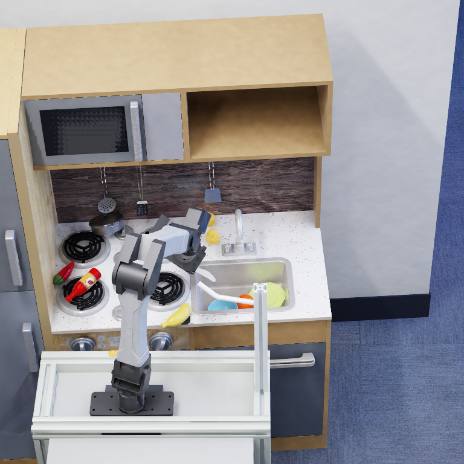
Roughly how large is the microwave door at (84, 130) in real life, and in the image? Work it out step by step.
Physical size ≈ 26.8 cm
Edge pixels: (28, 133), (143, 127)
Apparent size = √((143 − 28)² + (133 − 127)²) = 115 px
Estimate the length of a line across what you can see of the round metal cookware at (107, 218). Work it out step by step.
Physical size ≈ 9.3 cm
Edge pixels: (88, 222), (123, 215)
Apparent size = √((123 − 88)² + (222 − 215)²) = 36 px
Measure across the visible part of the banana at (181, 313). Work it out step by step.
Physical size ≈ 7.8 cm
Edge pixels: (168, 326), (190, 306)
Apparent size = √((190 − 168)² + (326 − 306)²) = 30 px
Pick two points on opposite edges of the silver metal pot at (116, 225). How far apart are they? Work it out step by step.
Physical size ≈ 8.8 cm
Edge pixels: (91, 231), (123, 223)
Apparent size = √((123 − 91)² + (231 − 223)²) = 33 px
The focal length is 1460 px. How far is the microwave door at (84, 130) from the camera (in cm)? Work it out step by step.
Depth = focal length × physical size ÷ apparent size = 1460 × 26.8 ÷ 115 = 340.2 cm
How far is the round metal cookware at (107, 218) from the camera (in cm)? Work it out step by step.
Depth = focal length × physical size ÷ apparent size = 1460 × 9.3 ÷ 36 = 377.2 cm
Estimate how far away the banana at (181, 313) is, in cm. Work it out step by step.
Depth = focal length × physical size ÷ apparent size = 1460 × 7.8 ÷ 30 = 379.6 cm
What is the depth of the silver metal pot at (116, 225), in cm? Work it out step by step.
Depth = focal length × physical size ÷ apparent size = 1460 × 8.8 ÷ 33 = 389.3 cm
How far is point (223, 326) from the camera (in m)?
3.71
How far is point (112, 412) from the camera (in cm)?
346.9
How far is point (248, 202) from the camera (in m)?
3.94
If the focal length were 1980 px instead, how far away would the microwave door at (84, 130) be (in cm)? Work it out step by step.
Depth = focal length × physical size ÷ apparent size = 1980 × 26.8 ÷ 115 = 461.4 cm
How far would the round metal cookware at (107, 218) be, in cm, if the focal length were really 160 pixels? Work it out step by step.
Depth = focal length × physical size ÷ apparent size = 160 × 9.3 ÷ 36 = 41.3 cm
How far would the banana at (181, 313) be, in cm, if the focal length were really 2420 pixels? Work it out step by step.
Depth = focal length × physical size ÷ apparent size = 2420 × 7.8 ÷ 30 = 629.2 cm
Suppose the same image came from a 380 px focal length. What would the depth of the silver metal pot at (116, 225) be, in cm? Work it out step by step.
Depth = focal length × physical size ÷ apparent size = 380 × 8.8 ÷ 33 = 101.3 cm
